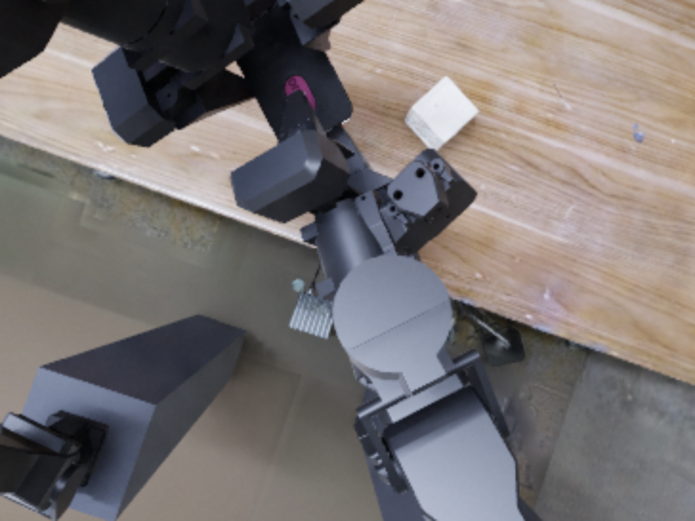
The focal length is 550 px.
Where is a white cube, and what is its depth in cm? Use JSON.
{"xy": [434, 126], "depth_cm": 60.2}
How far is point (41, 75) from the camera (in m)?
0.635
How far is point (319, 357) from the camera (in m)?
1.503
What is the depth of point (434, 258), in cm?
65.1
